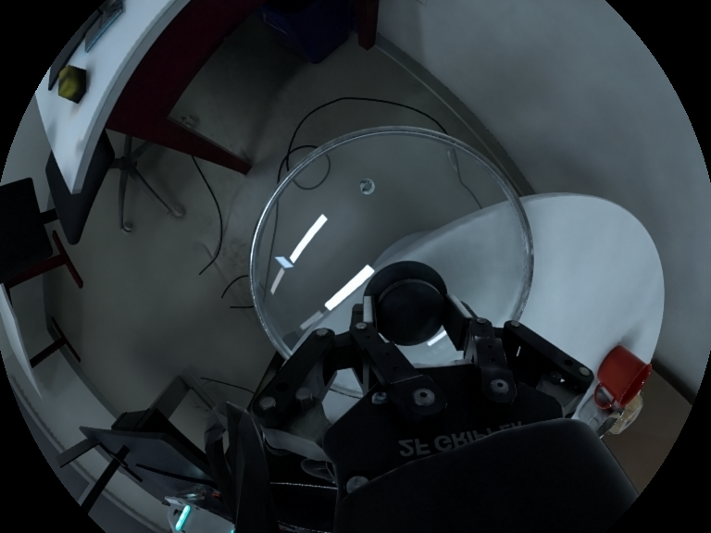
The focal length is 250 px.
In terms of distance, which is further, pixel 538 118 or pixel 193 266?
pixel 193 266

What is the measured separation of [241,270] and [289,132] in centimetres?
62.0

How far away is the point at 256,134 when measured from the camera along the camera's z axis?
0.869 meters

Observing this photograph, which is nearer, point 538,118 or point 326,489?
point 326,489

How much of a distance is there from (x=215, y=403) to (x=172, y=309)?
0.709 m

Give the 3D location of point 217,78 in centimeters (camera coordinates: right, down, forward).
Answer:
(-62.0, -84.4, 78.3)

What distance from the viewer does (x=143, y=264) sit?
104.8 cm

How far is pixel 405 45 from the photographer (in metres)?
0.630

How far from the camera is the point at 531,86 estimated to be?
39.5cm

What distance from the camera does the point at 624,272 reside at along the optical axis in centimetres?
21.8

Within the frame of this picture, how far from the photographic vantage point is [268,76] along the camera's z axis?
0.791m

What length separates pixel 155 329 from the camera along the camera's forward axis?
3.842 ft

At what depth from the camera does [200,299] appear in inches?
42.88

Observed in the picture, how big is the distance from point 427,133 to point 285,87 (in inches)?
37.77

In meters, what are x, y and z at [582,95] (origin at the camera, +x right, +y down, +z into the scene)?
(0.478, -0.359, 0.282)

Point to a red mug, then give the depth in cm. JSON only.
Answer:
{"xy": [615, 365], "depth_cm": 22.9}

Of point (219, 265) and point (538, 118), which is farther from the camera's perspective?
point (219, 265)

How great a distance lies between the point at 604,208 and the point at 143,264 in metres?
1.716
